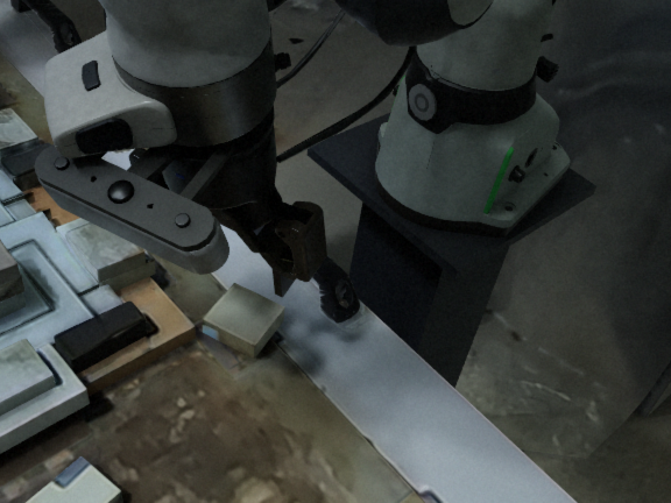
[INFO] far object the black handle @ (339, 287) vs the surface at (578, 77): surface at (578, 77)
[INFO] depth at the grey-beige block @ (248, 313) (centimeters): 64.6
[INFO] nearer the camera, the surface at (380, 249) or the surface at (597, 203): surface at (380, 249)
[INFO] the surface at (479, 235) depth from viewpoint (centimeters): 76.2
